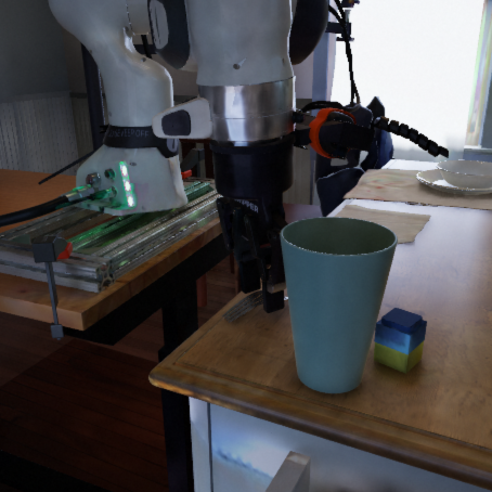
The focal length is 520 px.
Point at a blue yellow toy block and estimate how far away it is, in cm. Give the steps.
Position in the image: (397, 325)
Endpoints: (394, 349), (407, 311)
Apparent span = sqrt((407 - 394)^2 + (349 - 311)^2) = 40 px
Actual span: about 3.6 cm
Depth = focal length * actual span / apparent span = 520 * 3.6 / 40 = 46.8 cm
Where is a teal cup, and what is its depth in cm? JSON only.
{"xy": [327, 285], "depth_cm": 37.5}
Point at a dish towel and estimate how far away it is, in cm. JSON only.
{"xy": [378, 182], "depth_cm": 107.0}
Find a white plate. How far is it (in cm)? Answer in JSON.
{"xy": [439, 181], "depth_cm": 105.4}
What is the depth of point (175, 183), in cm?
89.4
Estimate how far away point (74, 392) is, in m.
1.91
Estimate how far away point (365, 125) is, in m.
1.86
